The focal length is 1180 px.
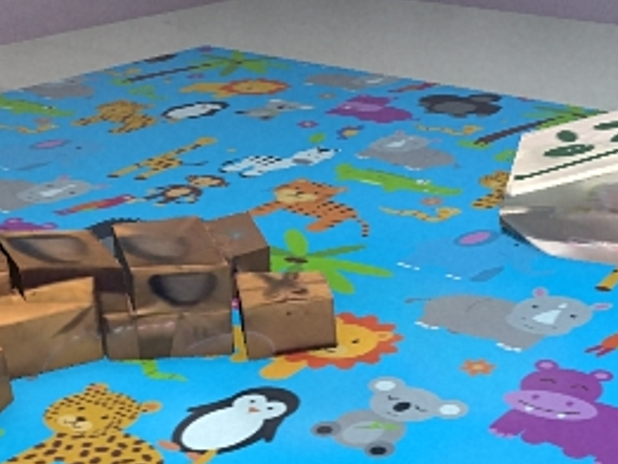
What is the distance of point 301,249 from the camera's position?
1.337 m

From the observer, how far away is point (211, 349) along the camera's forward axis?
1.092 meters

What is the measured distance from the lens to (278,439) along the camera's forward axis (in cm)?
95.1

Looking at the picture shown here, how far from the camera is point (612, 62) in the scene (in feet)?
7.247

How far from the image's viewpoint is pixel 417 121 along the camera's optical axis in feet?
5.999

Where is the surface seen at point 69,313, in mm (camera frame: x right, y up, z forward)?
(-208, -72, 1073)

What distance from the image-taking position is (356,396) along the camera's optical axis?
1010 mm

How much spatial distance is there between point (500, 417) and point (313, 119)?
3.159ft

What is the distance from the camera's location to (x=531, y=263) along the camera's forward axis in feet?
4.174

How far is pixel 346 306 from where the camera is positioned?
1187mm

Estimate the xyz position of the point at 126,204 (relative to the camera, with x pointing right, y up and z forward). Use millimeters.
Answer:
(-222, 33, 1502)

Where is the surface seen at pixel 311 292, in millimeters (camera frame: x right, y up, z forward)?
(3, -56, 1095)

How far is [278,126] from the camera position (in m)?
1.823
